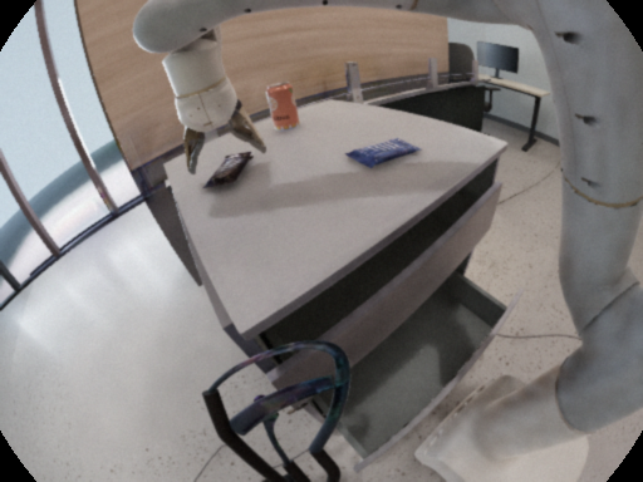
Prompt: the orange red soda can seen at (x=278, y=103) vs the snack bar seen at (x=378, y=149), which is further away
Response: The orange red soda can

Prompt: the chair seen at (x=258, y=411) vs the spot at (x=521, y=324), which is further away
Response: The spot at (x=521, y=324)

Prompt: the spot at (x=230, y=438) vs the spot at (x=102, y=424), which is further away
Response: The spot at (x=102, y=424)

